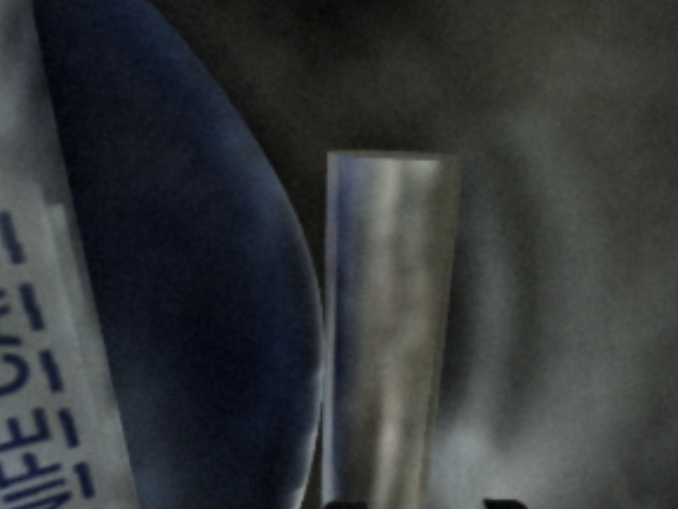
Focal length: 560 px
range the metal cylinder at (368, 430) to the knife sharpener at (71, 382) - 4.7 cm.
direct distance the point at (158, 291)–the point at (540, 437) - 7.6 cm.
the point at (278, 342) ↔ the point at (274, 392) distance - 0.9 cm.
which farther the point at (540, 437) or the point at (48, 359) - The point at (540, 437).
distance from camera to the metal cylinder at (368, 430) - 9.4 cm.
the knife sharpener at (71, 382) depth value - 7.7 cm.
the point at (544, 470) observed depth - 10.2 cm.
